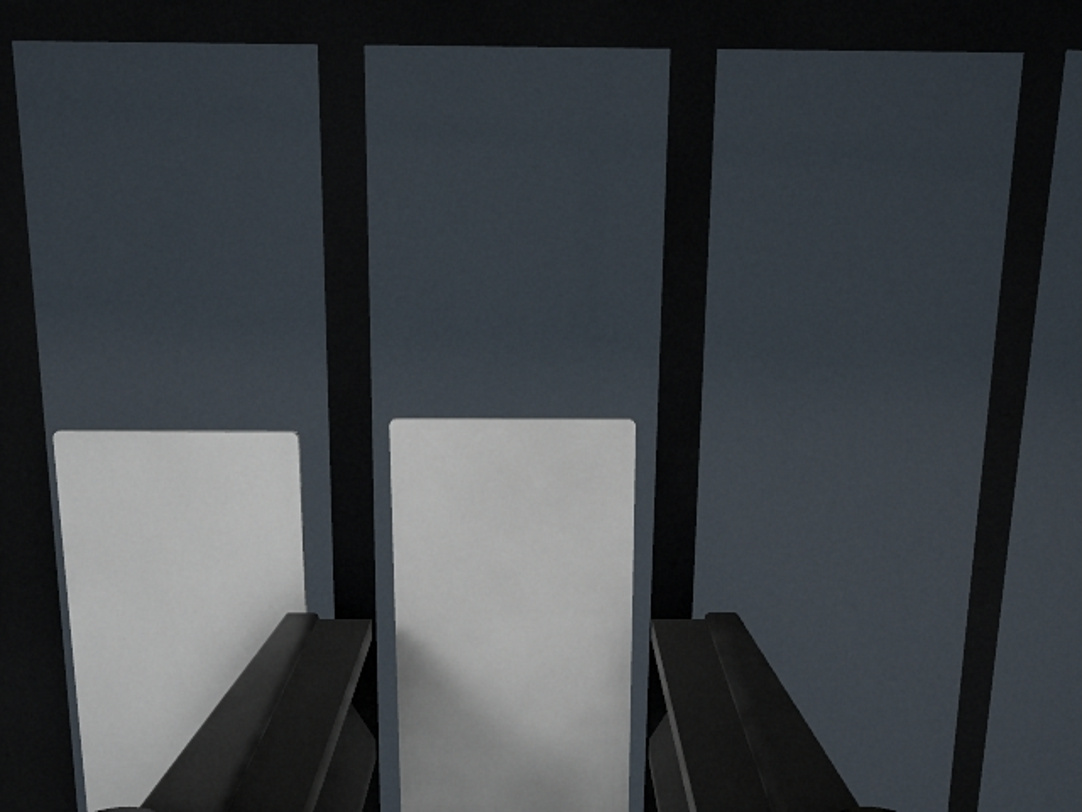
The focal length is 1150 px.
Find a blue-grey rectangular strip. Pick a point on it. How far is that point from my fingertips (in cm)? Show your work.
Where the fingertips would meet: pixel (512, 686), depth ≈ 16.4 cm
Blue-grey rectangular strip: pixel (841, 562), depth ≈ 16.5 cm
Forward = object depth - fingertip depth = 16.5 - 16.4 = 0.1 cm
Right of the fingertips ≈ 4.7 cm
Down from the fingertips ≈ -1.8 cm
Distance = sqrt(forward^2 + right^2 + down^2) = sqrt(0.1^2 + 4.7^2 + (-1.8)^2) = 5.0 cm
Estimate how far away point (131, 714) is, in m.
0.168
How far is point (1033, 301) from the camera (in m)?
0.159
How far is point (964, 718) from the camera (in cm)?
17.3
